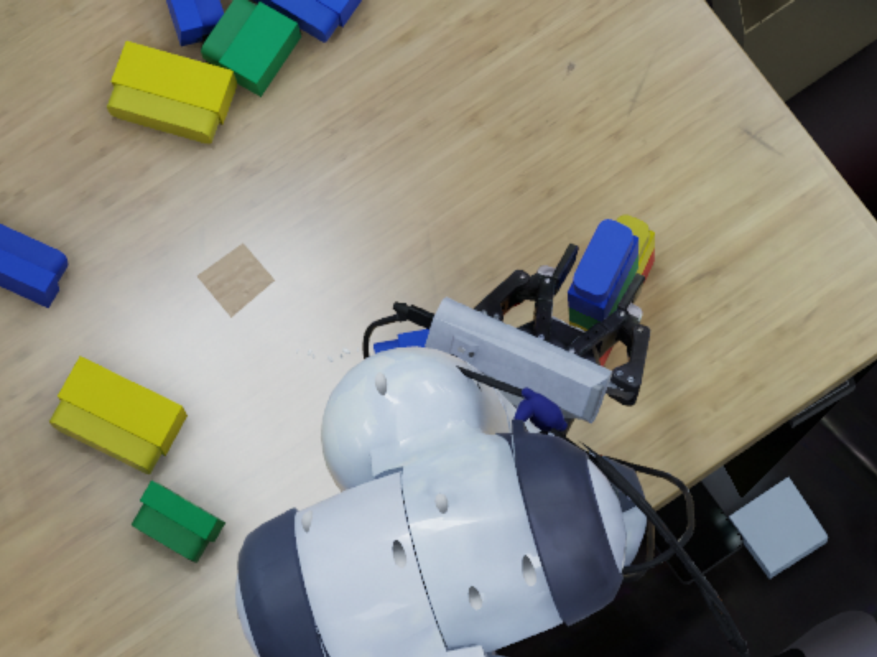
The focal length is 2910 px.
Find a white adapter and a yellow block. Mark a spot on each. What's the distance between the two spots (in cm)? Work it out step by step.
White adapter: at (792, 526), depth ≈ 307.2 cm
Yellow block: at (199, 109), depth ≈ 240.4 cm
Gap across the image ≈ 68.7 cm
Depth gap = 307.2 - 240.4 = 66.8 cm
Distance = √(gap across the image² + depth gap²) = √(68.7² + 66.8²) = 95.8 cm
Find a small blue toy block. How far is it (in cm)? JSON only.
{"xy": [607, 259], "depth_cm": 220.0}
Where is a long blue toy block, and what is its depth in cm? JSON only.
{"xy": [13, 269], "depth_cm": 236.9}
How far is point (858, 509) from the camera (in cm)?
310.4
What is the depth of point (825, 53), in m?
3.176
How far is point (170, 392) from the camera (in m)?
2.368
